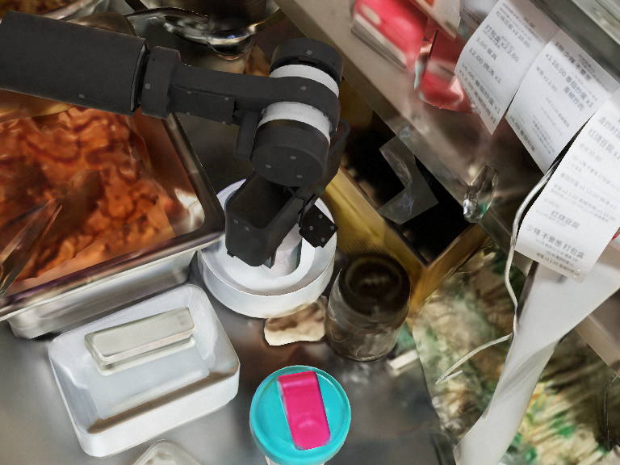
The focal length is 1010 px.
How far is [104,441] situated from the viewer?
96.4cm

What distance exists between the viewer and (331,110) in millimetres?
748

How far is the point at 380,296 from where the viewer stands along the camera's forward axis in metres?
1.014

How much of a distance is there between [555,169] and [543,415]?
1.435ft

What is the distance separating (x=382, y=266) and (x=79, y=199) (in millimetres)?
363

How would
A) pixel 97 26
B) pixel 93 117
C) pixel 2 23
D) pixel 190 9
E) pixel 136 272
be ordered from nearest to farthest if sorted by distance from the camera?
pixel 2 23 → pixel 136 272 → pixel 97 26 → pixel 93 117 → pixel 190 9

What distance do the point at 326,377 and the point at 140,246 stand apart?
303 mm

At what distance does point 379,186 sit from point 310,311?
0.197 m

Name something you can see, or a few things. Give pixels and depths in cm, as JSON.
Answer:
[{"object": "metal utensil", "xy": [33, 228], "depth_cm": 104.6}, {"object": "red packs", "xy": [404, 28], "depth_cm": 91.3}]

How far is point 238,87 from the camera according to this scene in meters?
0.746

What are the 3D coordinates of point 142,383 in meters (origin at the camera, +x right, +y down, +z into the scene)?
(-0.167, 0.151, 1.008)

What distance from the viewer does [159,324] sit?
99.8 centimetres

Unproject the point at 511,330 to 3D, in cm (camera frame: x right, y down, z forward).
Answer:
(21.3, 10.4, 106.8)

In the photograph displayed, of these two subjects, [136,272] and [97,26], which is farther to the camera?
[97,26]

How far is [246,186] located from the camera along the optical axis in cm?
89.7

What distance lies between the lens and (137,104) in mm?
760

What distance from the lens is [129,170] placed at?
1.178 meters
